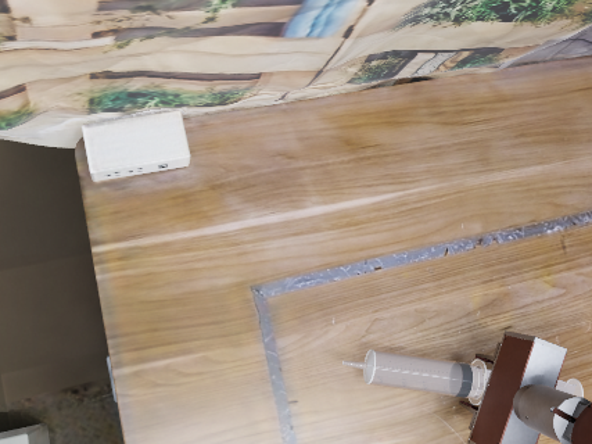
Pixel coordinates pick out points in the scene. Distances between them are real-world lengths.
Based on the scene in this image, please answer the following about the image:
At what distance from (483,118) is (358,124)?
210 mm

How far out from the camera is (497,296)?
1.084m

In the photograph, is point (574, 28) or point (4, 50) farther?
point (574, 28)

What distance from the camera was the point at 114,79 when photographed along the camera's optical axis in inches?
32.74

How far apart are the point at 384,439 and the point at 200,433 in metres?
0.262

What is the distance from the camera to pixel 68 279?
1792 millimetres

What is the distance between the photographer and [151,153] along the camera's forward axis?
3.183 ft

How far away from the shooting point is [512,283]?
3.587 feet

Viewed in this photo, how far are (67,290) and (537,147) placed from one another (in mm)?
1202

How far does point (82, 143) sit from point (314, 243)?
365mm

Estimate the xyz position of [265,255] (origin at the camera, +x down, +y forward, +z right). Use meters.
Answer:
(0.049, 1.022, -0.044)

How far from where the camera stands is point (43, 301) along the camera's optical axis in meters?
1.769

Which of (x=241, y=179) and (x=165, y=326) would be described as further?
(x=241, y=179)

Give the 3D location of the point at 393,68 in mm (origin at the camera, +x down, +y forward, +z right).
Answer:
(-217, 999, 137)

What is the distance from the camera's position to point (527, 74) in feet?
3.857

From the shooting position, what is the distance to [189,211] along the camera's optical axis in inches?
39.86

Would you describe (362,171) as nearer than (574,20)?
No
